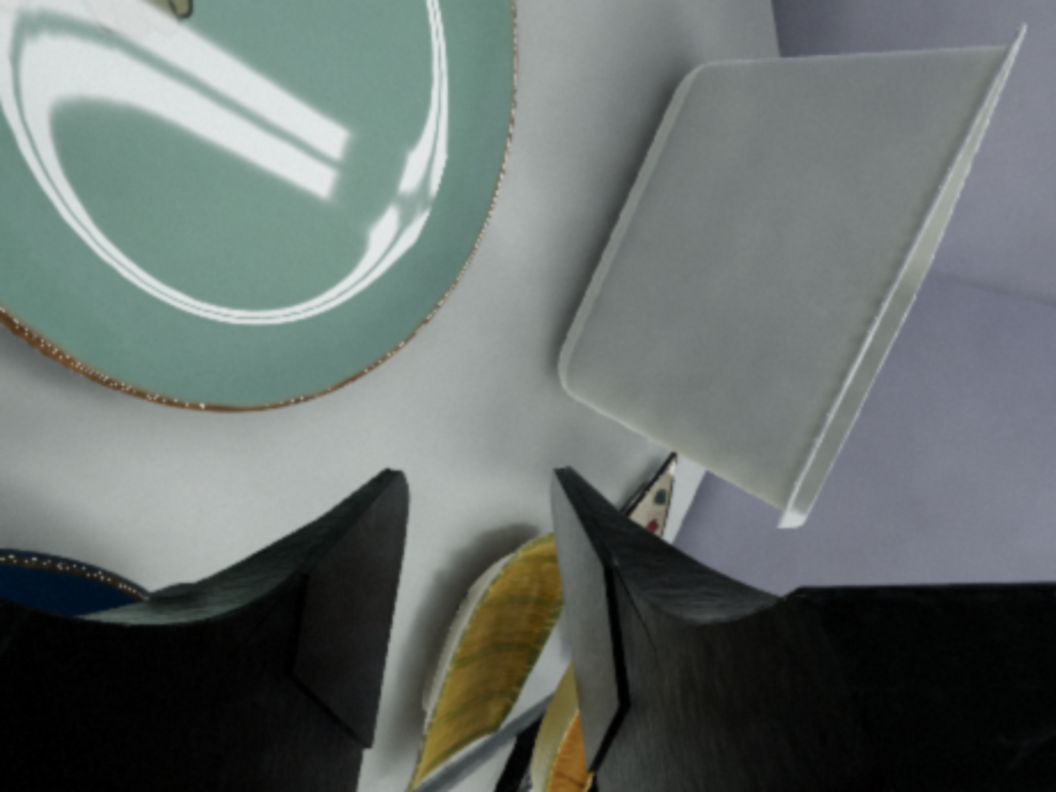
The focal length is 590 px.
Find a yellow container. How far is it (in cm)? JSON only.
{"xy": [471, 662], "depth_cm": 46.7}
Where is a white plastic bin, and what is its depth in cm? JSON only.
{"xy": [795, 292], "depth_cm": 31.0}
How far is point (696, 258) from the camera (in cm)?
34.3
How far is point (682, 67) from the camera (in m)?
0.383
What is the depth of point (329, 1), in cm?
17.9
